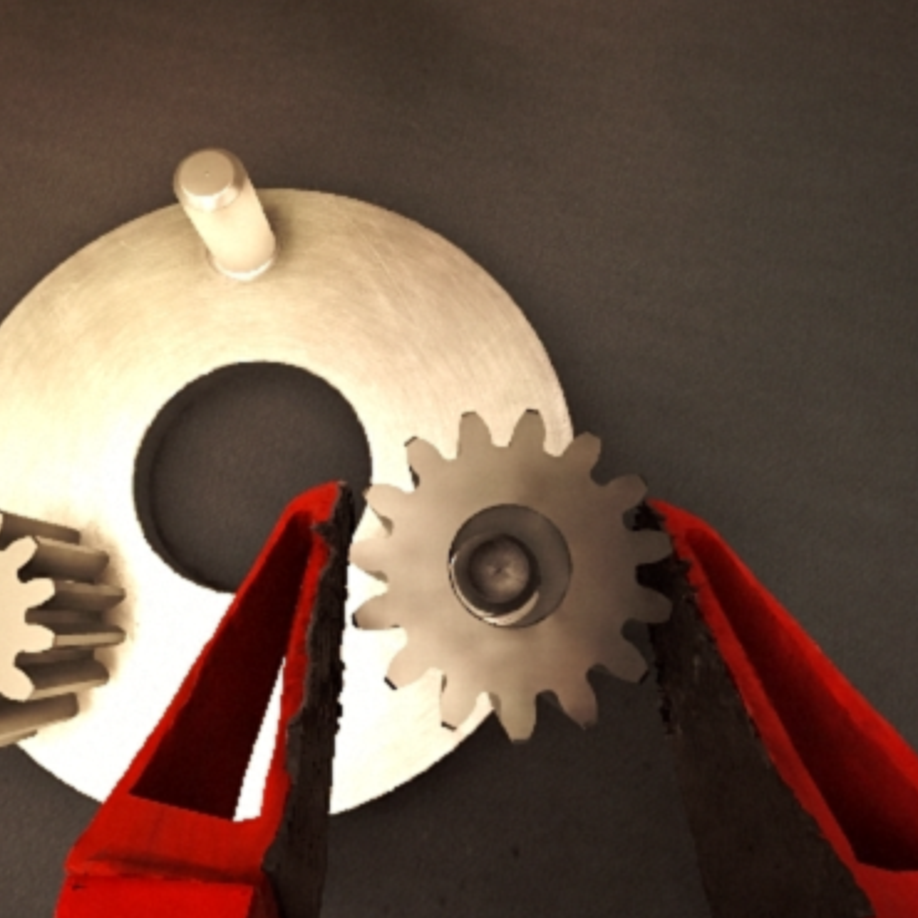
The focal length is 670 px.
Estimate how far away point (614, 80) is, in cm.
17.2
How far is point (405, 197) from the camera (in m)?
0.165
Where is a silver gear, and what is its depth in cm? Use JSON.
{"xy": [524, 499], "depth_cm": 8.7}
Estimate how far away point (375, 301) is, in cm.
14.9
